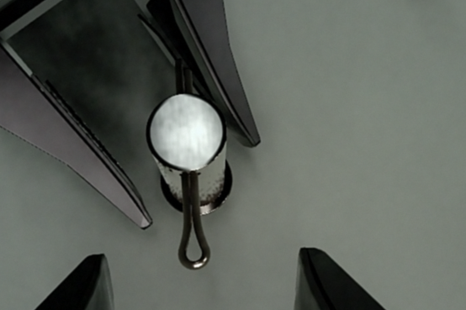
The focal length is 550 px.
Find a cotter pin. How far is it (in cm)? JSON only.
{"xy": [193, 183], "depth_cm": 13.5}
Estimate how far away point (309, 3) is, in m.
0.21
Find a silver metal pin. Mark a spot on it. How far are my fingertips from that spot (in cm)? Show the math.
Where the fingertips would meet: at (199, 282), depth ≈ 9.8 cm
Silver metal pin: at (196, 140), depth ≈ 13.3 cm
Forward = object depth - fingertip depth = 13.3 - 9.8 = 3.5 cm
Right of the fingertips ≈ 0.0 cm
Down from the fingertips ≈ -2.7 cm
Straight-line distance = sqrt(forward^2 + right^2 + down^2) = sqrt(3.5^2 + 0.0^2 + (-2.7)^2) = 4.4 cm
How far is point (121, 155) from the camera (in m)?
0.20
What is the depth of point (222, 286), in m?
0.19
